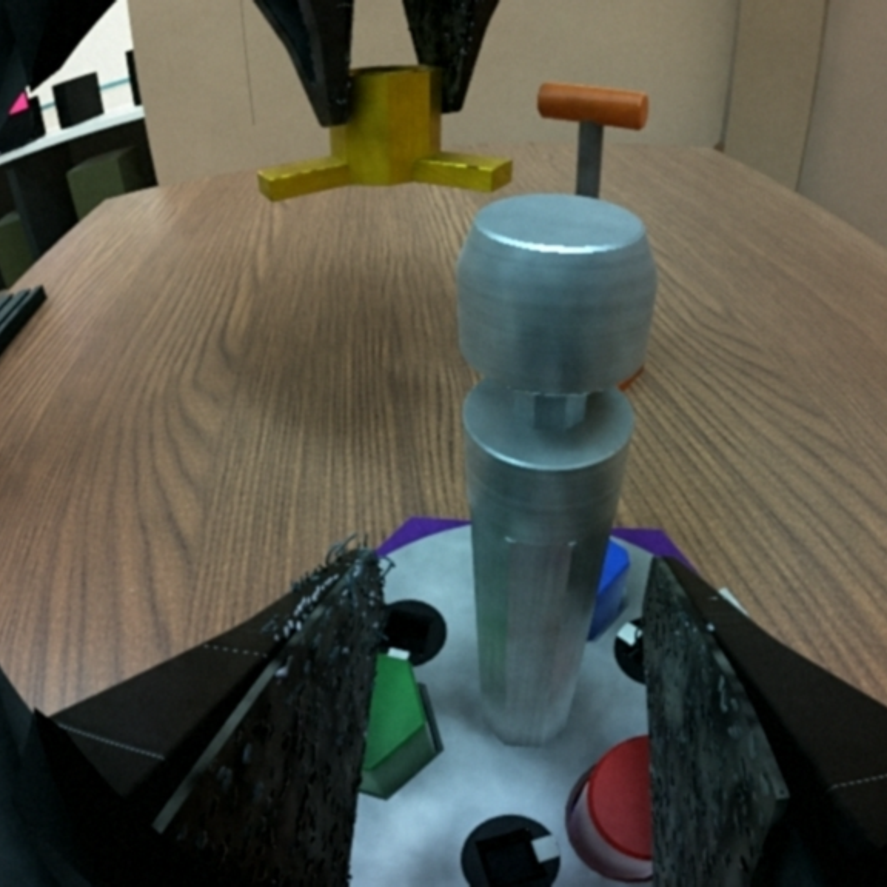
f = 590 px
gripper axis vs the yellow three-armed collar at (391, 147): inside 0.04 m? Yes or no?
No.
lateral/vertical alignment correction for pixel (847, 646)
0.111 m to the right and 0.069 m down.
hmm, pixel (755, 427)... left of my hand or right?
Right.
How far should I advance the hand so its fingertips are level with the yellow three-armed collar at (391, 147)?
0.117 m.
Depth reading at pixel (755, 427)?
0.250 m.
How far is pixel (847, 646) in front of your fingers, counting only the direction they point?
0.040 m.
